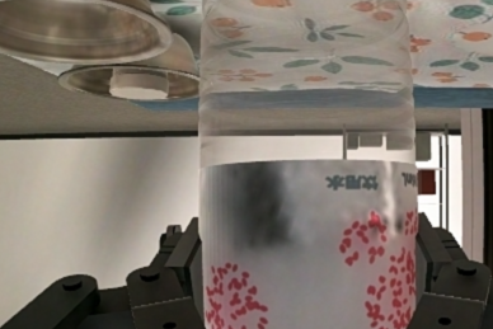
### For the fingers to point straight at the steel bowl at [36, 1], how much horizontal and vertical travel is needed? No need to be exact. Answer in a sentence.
Lining up the fingers on the steel bowl at [36, 1] means moving them 19cm left and 9cm up.

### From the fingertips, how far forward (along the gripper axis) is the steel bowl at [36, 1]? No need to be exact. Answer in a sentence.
The axial distance from the jaws to the steel bowl at [36, 1] is 17cm.

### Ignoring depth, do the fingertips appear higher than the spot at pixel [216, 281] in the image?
Yes.

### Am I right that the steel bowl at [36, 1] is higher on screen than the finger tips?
Yes.

